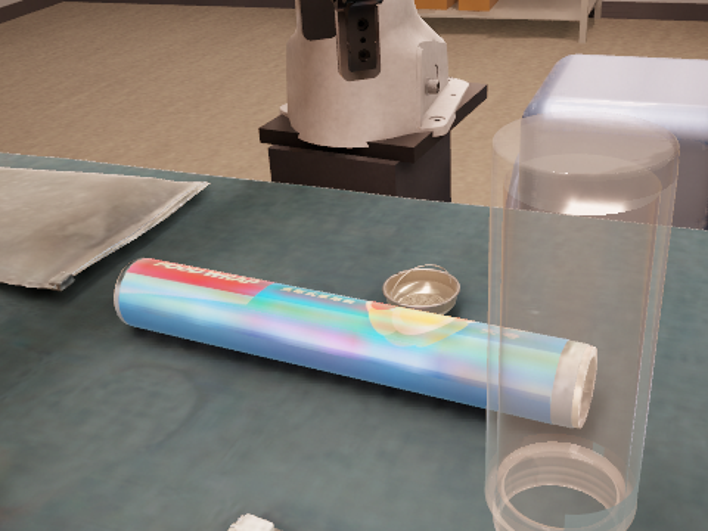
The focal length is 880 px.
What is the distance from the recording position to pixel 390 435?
1.561ft

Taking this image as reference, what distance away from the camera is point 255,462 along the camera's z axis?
464 mm

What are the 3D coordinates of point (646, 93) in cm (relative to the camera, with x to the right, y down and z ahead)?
(28.7, -16.8, 85.9)

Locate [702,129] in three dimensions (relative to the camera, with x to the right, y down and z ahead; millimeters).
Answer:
(321, -125, 806)

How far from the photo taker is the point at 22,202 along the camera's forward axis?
0.735 m

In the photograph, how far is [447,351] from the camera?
1.555 ft

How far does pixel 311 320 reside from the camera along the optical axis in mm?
508

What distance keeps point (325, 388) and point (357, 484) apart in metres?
0.084

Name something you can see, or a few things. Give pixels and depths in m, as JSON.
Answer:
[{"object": "grey bag", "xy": [102, 213], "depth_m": 0.705}, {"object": "clear bottle", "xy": [592, 332], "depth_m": 0.319}]

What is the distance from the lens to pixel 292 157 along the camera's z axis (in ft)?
2.853

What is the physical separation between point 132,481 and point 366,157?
1.506 ft

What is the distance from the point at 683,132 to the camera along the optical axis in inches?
31.95

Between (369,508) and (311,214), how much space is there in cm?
34.4

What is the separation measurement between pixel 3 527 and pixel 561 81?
69.0cm

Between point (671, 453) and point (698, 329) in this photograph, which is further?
point (698, 329)

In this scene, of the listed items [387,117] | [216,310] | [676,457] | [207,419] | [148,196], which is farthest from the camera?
[387,117]

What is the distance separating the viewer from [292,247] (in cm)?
68.0

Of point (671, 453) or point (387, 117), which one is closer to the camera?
point (671, 453)
